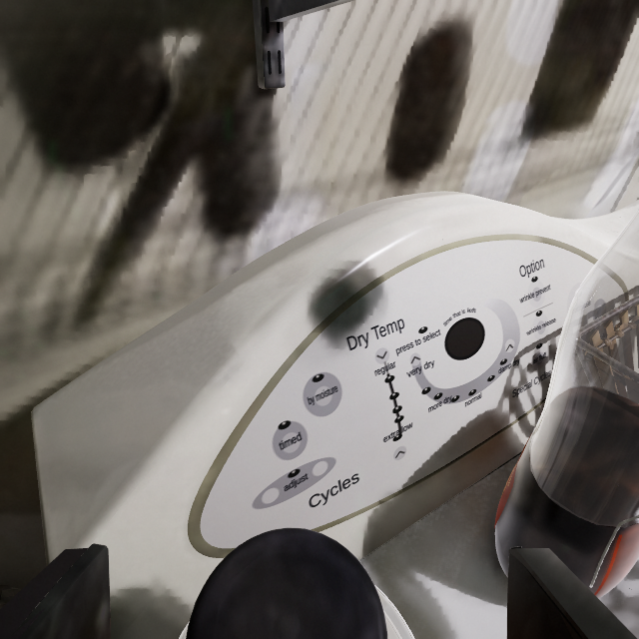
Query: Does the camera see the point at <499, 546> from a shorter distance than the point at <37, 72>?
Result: yep
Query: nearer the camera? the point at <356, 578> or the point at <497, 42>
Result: the point at <356, 578>
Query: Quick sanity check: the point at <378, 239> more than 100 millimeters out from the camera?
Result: yep
